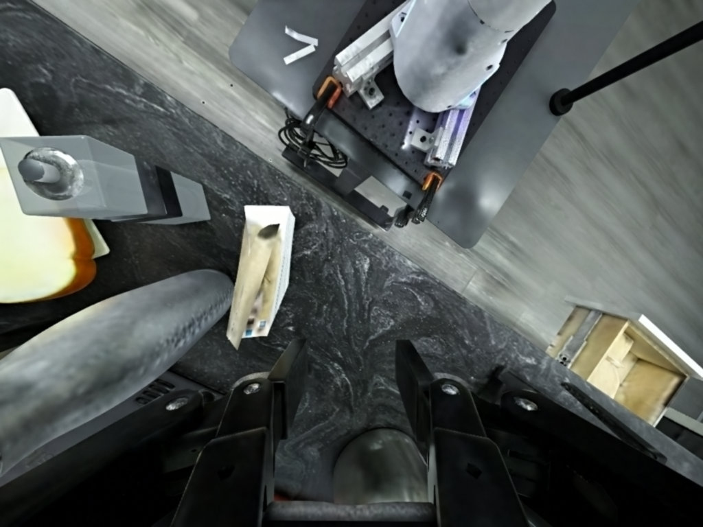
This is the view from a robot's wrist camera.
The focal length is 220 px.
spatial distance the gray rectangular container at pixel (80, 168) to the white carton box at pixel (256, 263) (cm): 12
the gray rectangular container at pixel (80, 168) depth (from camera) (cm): 14
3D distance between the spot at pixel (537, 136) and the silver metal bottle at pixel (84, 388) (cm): 77
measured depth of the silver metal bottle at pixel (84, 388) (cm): 11
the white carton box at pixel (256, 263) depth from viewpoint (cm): 15
